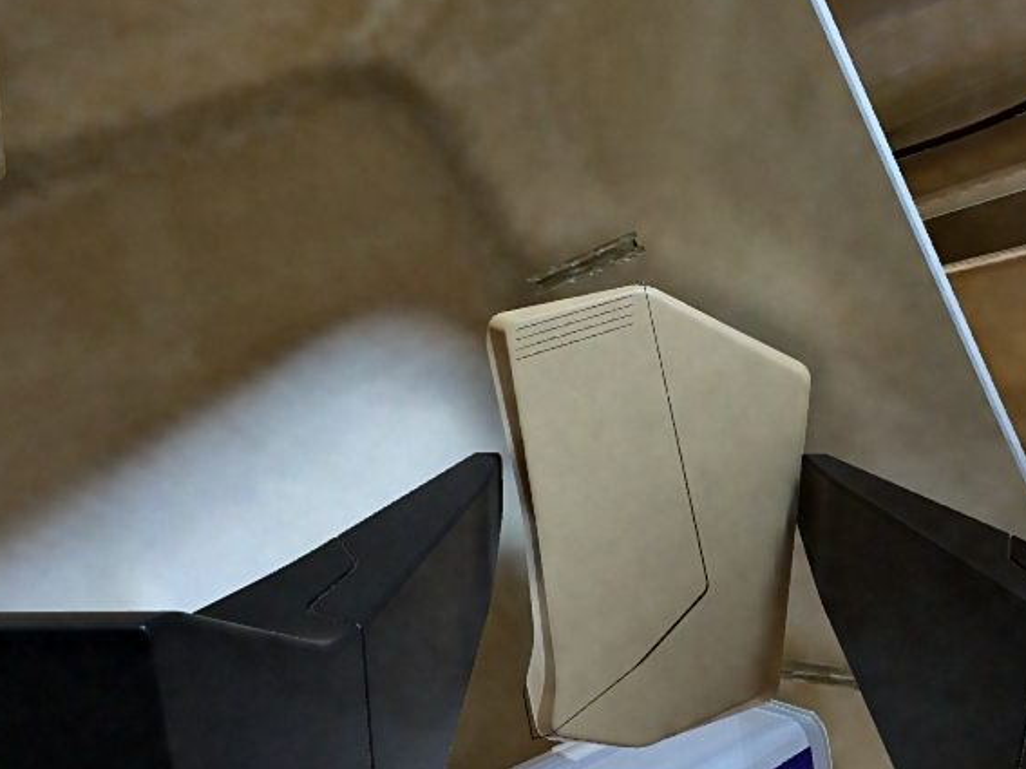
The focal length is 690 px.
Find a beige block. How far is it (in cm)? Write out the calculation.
Position in the image: (636, 438)
Edge pixels: (639, 284), (690, 730)
Span in pixels = √((690 - 639)² + (730 - 284)²) = 449 px
Actual span ≈ 6.2 cm
Distance from the camera = focal length × actual span / span in pixels = 690 × 6.2 / 449 = 9.5 cm
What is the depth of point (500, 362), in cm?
9.8
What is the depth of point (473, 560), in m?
0.084
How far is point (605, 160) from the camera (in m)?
0.138
